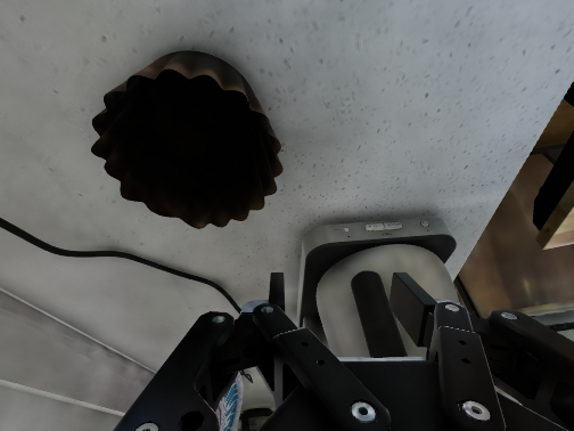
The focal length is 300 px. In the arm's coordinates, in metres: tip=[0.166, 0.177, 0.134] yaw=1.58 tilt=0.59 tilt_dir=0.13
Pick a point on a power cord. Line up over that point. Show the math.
Power cord: pixel (6, 226)
Where the gripper would land: (302, 136)
Gap right in the image ≈ -0.252 m
Gap up in the image ≈ -0.042 m
Image right, in the arm's axes = (cos(yaw), sin(yaw)) = (cos(1.58), sin(1.58)) = (-0.009, 1.000)
Image up, in the arm's axes = (-sin(yaw), cos(yaw)) = (-1.000, -0.009)
Move = gap right · image right + gap up · image up = -0.252 · (-0.009, 1.000) + (-0.042) · (-1.000, -0.009) = (0.044, -0.252) m
Goal = tip + move = (0.166, 0.177) + (0.044, -0.252) = (0.210, -0.075) m
Length of the move = √(0.044² + (-0.252)²) = 0.256 m
Lined up before the move (within 0.02 m)? 0.256 ≥ 0.02, so no
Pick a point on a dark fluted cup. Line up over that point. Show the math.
Dark fluted cup: pixel (223, 139)
Where the gripper would land: (302, 136)
Gap right in the image ≈ -0.067 m
Gap up in the image ≈ 0.002 m
Image right, in the arm's axes = (cos(yaw), sin(yaw)) = (cos(1.58), sin(1.58)) = (-0.009, 1.000)
Image up, in the arm's axes = (-sin(yaw), cos(yaw)) = (-1.000, -0.009)
Move = gap right · image right + gap up · image up = -0.067 · (-0.009, 1.000) + 0.002 · (-1.000, -0.009) = (-0.001, -0.067) m
Goal = tip + move = (0.166, 0.177) + (-0.001, -0.067) = (0.165, 0.110) m
Length of the move = √((-0.001)² + (-0.067)²) = 0.067 m
Lined up before the move (within 0.02 m)? 0.067 ≥ 0.02, so no
